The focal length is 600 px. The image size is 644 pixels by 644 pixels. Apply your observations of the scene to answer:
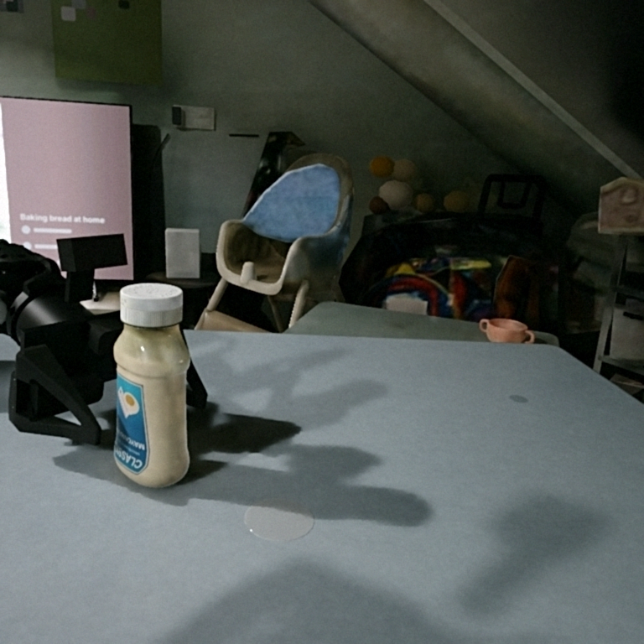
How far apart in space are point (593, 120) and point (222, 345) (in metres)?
1.485

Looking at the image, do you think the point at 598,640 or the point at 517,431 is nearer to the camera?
the point at 598,640

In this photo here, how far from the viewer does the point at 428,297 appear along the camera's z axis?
6.781 ft

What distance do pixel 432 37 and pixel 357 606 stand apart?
187.9 centimetres

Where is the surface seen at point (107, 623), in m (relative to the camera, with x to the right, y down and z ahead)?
(-0.109, 0.153, 0.306)

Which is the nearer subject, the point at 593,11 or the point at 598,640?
the point at 598,640

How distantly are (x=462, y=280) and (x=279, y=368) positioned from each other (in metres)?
1.500

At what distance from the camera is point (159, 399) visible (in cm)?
40.2

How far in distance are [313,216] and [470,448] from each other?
154.6cm

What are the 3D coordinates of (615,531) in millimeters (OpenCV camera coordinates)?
(205, 146, 420)

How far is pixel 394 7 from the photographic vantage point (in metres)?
1.841

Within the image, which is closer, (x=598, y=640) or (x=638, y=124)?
(x=598, y=640)

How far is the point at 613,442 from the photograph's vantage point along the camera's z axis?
0.553 metres

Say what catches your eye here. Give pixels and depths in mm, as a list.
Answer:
- pink cup (505, 334): 1612 mm
- bottle (147, 404): 402 mm
- high chair (288, 216): 1991 mm

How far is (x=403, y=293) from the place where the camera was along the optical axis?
2.108m

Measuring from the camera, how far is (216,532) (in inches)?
15.04

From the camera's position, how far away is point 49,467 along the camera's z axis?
17.13 inches

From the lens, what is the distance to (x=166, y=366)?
39.3cm
